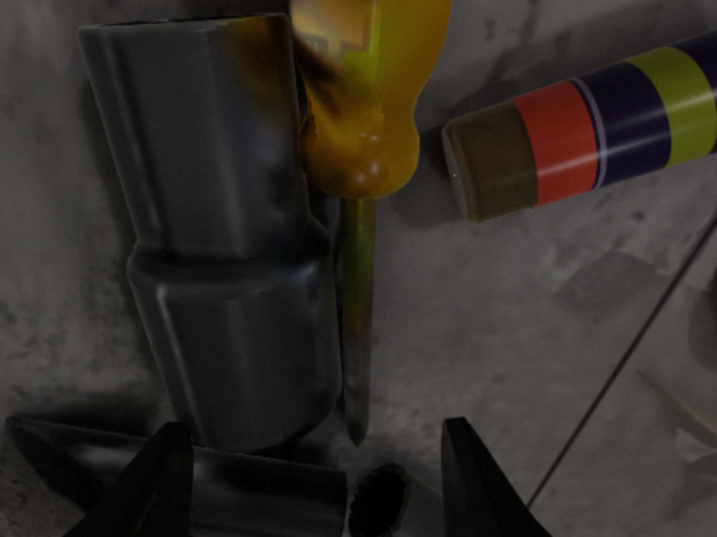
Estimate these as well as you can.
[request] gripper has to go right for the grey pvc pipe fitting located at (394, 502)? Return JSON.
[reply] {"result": true}
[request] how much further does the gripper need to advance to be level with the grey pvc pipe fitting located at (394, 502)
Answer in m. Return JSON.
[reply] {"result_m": 0.047}
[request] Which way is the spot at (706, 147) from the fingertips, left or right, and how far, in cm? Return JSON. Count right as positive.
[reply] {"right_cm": 7.4}
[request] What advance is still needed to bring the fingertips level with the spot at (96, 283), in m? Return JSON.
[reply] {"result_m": 0.036}
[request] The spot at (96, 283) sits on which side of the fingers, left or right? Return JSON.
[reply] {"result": "left"}
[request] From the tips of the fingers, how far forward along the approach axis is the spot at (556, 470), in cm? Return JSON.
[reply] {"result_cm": 5.1}
